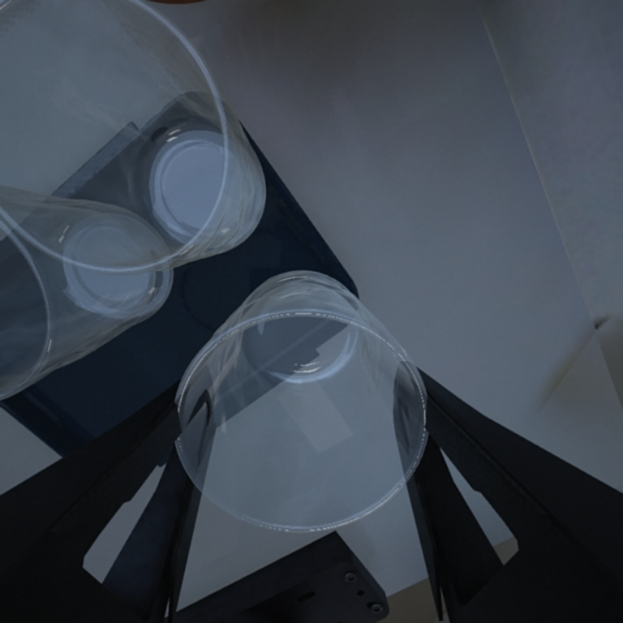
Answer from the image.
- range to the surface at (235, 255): 17.2 centimeters.
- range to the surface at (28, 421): 18.3 centimeters.
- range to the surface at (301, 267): 17.5 centimeters.
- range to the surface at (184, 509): 7.8 centimeters.
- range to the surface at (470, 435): 6.0 centimeters.
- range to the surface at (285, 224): 16.9 centimeters.
